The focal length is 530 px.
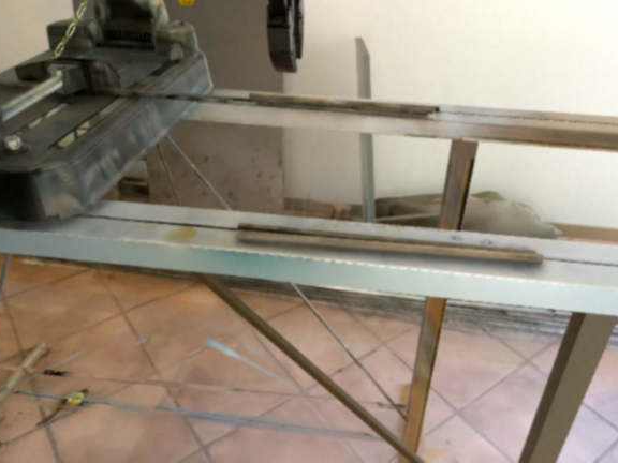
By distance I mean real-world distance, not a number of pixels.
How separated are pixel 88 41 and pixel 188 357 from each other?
105.8 centimetres

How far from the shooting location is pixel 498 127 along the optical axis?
71.7 cm

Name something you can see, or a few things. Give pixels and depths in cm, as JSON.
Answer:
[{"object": "short rod", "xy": [259, 236], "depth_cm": 48.8}]

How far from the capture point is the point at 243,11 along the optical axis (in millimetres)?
1663

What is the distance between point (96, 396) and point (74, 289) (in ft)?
1.669

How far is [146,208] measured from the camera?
54.5cm

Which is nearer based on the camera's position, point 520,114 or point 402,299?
point 520,114

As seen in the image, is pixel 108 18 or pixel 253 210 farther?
pixel 253 210

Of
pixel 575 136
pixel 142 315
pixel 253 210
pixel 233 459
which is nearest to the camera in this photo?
pixel 575 136

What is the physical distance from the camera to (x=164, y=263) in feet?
1.659

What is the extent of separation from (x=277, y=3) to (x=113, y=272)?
1.588 metres

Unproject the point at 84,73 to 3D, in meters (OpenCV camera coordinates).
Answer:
(-0.259, -0.183, 0.620)

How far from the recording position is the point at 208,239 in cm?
49.7

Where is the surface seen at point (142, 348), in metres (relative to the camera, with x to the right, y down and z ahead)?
(-0.513, 0.362, 1.646)

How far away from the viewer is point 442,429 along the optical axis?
1.391 metres

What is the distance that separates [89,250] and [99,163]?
0.305ft

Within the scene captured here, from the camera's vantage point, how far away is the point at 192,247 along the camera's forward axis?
1.603ft

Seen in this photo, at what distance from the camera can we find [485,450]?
133.7 centimetres
